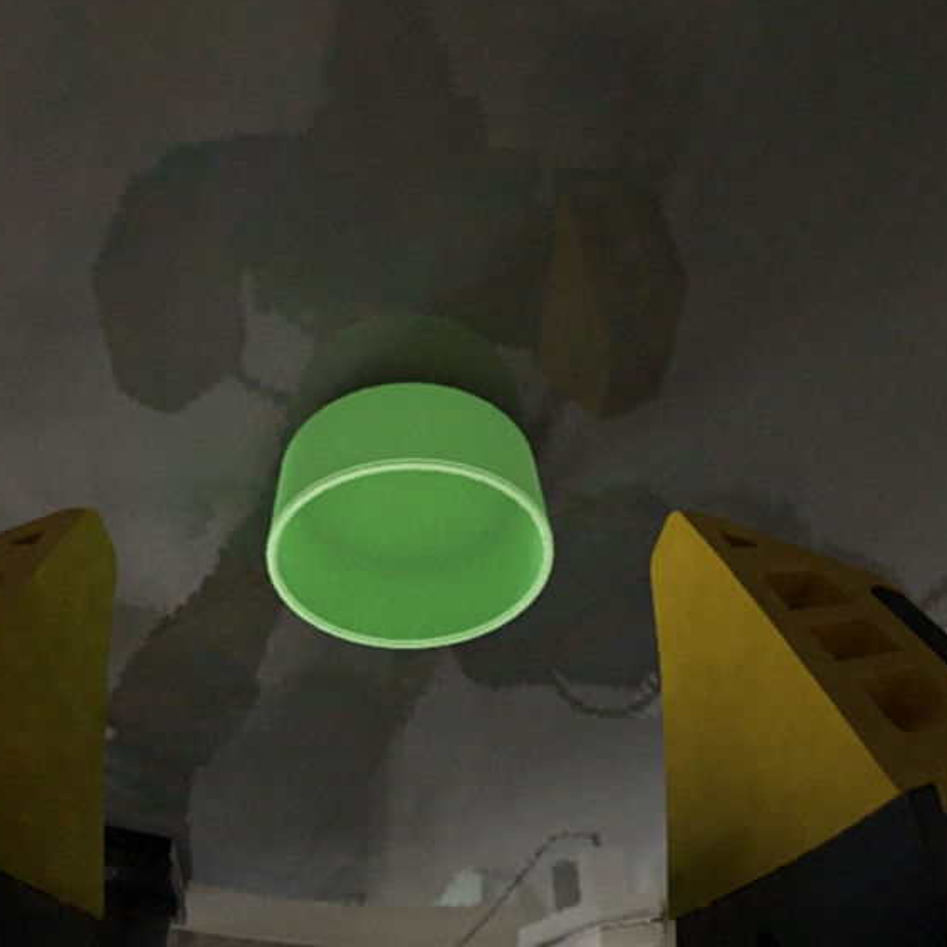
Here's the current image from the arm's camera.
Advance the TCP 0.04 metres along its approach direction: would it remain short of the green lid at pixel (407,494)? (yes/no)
No.

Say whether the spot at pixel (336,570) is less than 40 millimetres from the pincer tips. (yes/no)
Yes.

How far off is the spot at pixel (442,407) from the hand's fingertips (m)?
0.023 metres.

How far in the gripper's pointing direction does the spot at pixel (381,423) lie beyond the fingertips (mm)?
8 millimetres.

